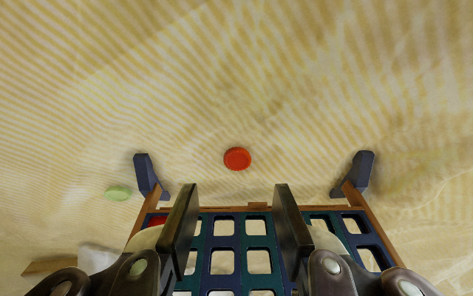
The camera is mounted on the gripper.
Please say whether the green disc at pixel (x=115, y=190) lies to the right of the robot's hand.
No.

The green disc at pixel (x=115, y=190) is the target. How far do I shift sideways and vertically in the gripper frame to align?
6.0 inches left, then 2.9 inches down.

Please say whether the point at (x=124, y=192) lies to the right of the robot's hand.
No.

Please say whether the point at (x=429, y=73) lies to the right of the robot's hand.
Yes.

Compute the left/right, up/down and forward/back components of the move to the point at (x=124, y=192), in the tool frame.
5.7 inches left, then 3.1 inches down, then 3.8 inches forward.

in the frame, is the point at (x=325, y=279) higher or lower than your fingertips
Lower.

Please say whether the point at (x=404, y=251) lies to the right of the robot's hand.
Yes.

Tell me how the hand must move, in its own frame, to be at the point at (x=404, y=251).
12.8 inches right, then 9.9 inches down, then 5.2 inches forward.

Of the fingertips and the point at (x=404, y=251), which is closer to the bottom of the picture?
The point at (x=404, y=251).

